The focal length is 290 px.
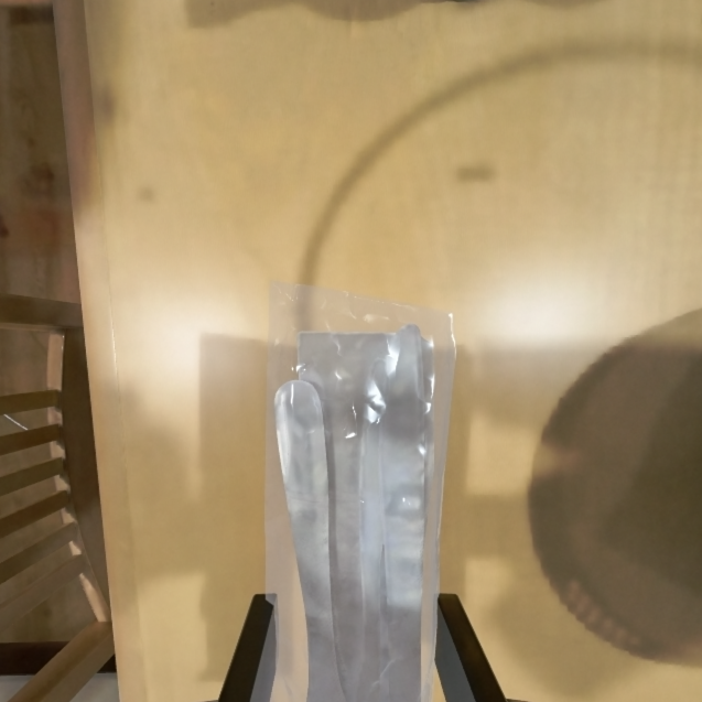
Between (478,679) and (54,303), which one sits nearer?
(478,679)

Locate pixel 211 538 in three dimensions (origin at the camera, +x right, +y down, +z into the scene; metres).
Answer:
(-0.083, 0.111, 0.157)

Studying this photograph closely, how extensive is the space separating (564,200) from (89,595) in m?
0.656

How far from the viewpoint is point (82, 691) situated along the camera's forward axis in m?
0.733

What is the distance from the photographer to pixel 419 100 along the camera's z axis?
167 mm

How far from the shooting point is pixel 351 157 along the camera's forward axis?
0.165 m

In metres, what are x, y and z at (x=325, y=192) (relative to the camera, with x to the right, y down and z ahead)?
(-0.015, -0.085, 0.164)

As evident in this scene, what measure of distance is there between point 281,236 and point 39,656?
1.604m

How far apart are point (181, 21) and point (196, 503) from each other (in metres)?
0.264

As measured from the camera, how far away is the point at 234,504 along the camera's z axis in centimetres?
15.8

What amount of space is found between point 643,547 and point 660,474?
4.4 centimetres

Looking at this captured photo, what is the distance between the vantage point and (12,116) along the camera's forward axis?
907mm

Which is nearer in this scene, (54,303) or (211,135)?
(211,135)

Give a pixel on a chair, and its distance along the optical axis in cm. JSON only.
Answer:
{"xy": [82, 666], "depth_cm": 29.9}

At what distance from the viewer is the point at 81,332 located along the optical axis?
0.377 meters

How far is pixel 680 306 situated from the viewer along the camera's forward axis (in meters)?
0.171

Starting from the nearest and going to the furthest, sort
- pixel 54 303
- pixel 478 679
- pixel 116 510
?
pixel 478 679, pixel 116 510, pixel 54 303

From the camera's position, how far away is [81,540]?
353 millimetres

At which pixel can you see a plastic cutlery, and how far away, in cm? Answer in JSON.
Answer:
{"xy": [374, 623], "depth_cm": 7.4}
